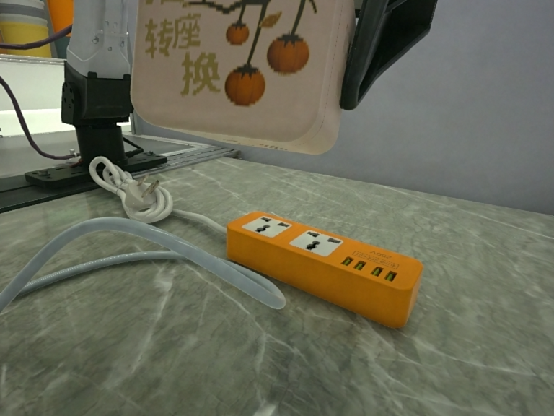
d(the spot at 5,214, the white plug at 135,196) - 161 mm
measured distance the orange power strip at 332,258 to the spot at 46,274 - 228 mm
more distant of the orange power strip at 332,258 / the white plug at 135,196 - the white plug
